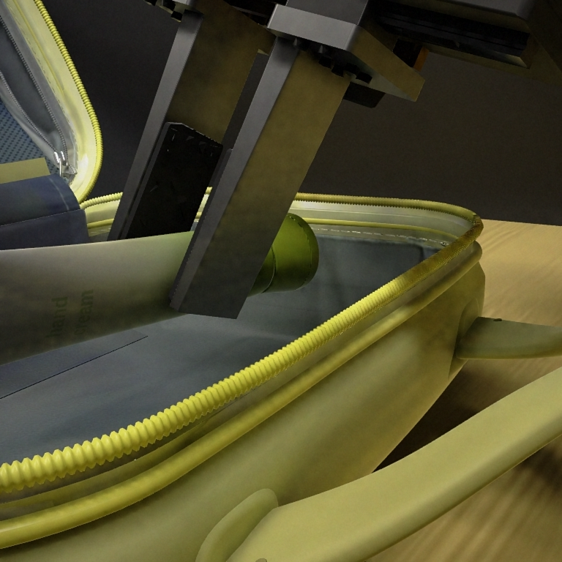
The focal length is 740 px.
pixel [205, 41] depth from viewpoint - 20.6 cm
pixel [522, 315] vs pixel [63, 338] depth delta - 23.3 cm
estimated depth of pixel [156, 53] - 80.9 cm
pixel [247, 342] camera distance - 36.6 cm
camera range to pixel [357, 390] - 18.7 cm
